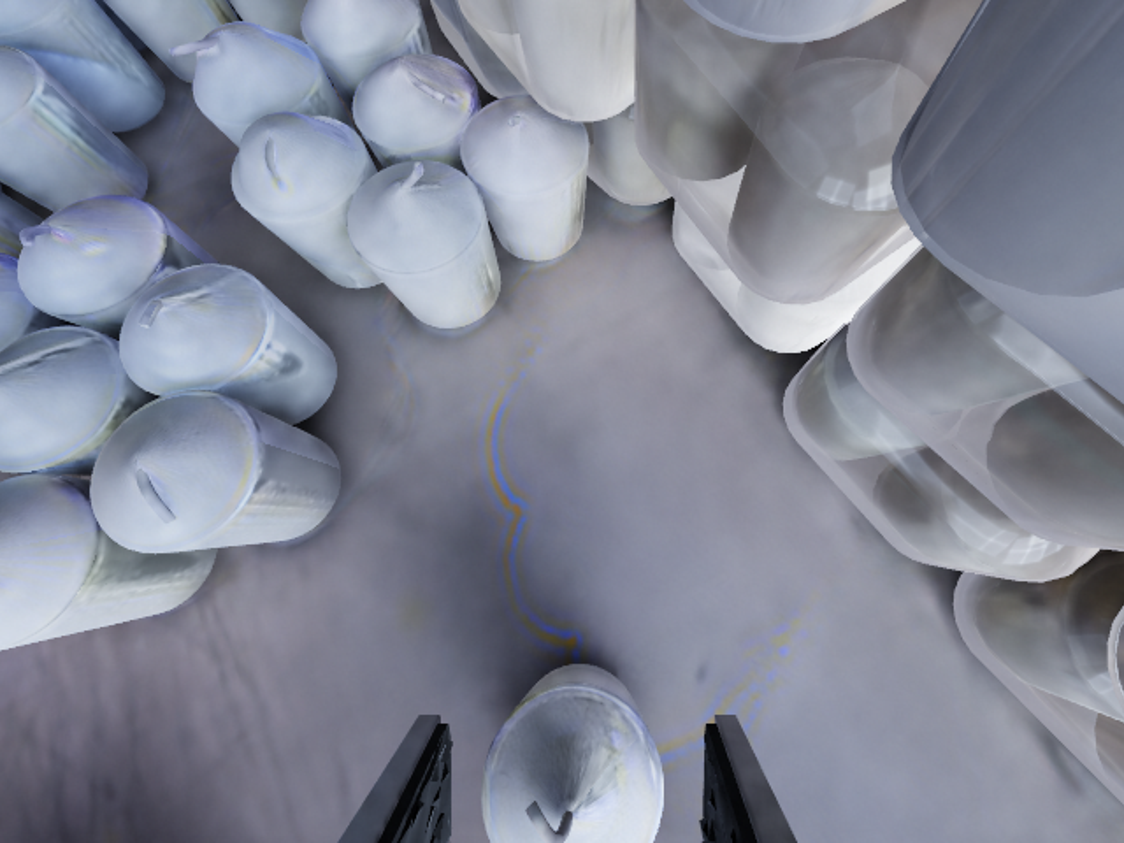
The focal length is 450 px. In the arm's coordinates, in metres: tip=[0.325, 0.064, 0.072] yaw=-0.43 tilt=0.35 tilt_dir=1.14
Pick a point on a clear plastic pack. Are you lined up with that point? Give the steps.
Clear plastic pack: pixel (980, 540)
Where the gripper would land: (578, 763)
Offset right in the picture ~ 0.094 m
Offset up in the picture ~ 0.043 m
Picture right, in the arm's axes = (cos(yaw), sin(yaw)) = (cos(-0.43), sin(-0.43)) = (0.909, -0.417)
Picture up, in the arm's axes = (-sin(yaw), cos(yaw)) = (0.417, 0.909)
Move = offset right * picture right + offset up * picture up = 0.094 * (0.909, -0.417) + 0.043 * (0.417, 0.909) = (0.103, 0.000) m
Target = tip + move = (0.325, 0.064) + (0.103, 0.000) = (0.428, 0.064) m
Distance to move = sqrt(0.103**2 + 0.000**2) = 0.103 m
Lined up (within 0.02 m)? 0.103 >= 0.02, so no
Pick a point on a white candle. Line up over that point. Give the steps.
White candle: pixel (178, 334)
Where the gripper would land: (578, 763)
Offset right in the picture ~ -0.098 m
Offset up in the picture ~ 0.091 m
Picture right, in the arm's axes = (cos(yaw), sin(yaw)) = (cos(-0.43), sin(-0.43)) = (0.909, -0.417)
Picture up, in the arm's axes = (-sin(yaw), cos(yaw)) = (0.417, 0.909)
Move = offset right * picture right + offset up * picture up = -0.098 * (0.909, -0.417) + 0.091 * (0.417, 0.909) = (-0.051, 0.124) m
Target = tip + move = (0.325, 0.064) + (-0.051, 0.124) = (0.274, 0.188) m
Distance to move = sqrt((-0.051)**2 + 0.124**2) = 0.134 m
Already lined up (within 0.02 m)? 0.134 >= 0.02, so no
